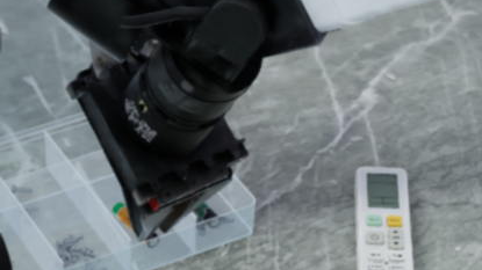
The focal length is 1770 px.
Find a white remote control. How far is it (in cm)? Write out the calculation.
Position in the image: (374, 238)
Edges: (356, 251), (412, 249)
Size in pixels = √((412 - 356)² + (251 - 249)²) = 56 px
Actual size ≈ 3.7 cm
Depth = focal length × actual size / size in pixels = 1770 × 3.7 / 56 = 116.9 cm
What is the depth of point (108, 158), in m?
1.142
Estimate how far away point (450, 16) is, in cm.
143.3
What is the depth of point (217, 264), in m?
1.185
